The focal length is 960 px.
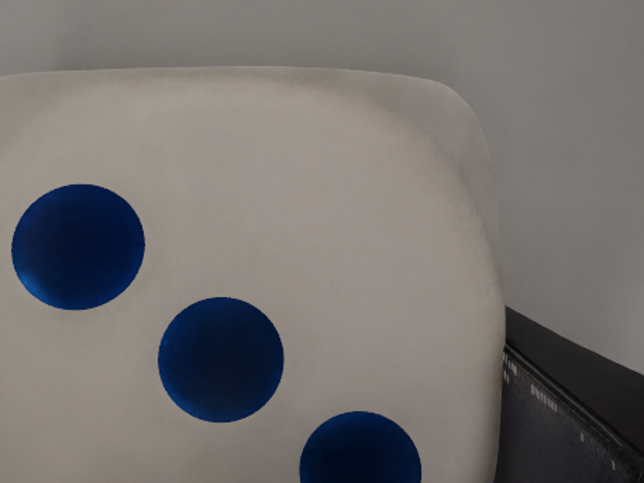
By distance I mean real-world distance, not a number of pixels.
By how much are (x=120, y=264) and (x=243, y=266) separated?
1.6cm

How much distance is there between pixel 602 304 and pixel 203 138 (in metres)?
0.122

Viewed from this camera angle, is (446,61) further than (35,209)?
Yes

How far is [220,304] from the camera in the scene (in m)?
0.126

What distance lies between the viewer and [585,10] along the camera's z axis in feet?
0.682

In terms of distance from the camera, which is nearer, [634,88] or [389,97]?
[389,97]

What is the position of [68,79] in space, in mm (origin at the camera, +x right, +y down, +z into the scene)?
(-34, -22, 127)

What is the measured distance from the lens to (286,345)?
0.127 m

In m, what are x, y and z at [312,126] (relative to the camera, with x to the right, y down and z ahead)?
(-0.001, -0.015, 0.124)

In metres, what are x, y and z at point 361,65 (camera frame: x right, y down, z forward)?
(0.008, -0.037, 0.206)

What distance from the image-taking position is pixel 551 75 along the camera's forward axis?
0.685 ft

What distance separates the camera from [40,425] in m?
0.125

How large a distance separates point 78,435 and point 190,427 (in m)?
0.015

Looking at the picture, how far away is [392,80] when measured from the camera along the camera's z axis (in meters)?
0.134

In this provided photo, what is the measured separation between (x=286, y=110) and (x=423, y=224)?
0.023 metres

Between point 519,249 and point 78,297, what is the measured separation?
115 mm

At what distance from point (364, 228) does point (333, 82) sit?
0.78 inches

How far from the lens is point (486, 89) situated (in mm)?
208

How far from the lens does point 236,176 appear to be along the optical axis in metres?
0.124

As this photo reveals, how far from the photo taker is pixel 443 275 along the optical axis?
0.126m

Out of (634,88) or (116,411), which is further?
(634,88)
